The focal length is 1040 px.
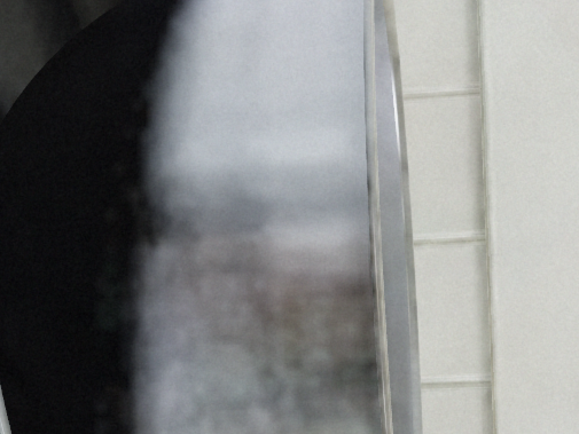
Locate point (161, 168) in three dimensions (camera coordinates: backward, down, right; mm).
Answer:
(-226, -10, -28)

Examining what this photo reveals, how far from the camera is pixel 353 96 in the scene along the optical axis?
0.727ft

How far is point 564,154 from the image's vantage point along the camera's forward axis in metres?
0.56

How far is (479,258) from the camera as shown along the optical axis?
0.59 m

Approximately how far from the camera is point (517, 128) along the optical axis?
22.17 inches

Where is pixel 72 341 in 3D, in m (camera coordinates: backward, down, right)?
(-0.230, 0.027, -0.047)

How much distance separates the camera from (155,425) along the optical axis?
0.22m

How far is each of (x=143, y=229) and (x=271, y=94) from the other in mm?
40

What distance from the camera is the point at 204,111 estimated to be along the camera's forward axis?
0.23 meters

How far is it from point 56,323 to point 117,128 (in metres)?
0.04

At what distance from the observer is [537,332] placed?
57.1 cm

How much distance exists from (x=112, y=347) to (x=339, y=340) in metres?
0.05

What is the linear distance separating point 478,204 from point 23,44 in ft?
1.06

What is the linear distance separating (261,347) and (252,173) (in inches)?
1.44

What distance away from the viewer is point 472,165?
1.921 ft

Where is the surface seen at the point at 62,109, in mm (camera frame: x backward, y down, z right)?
(-250, -25, -53)

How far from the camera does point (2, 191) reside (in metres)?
0.25
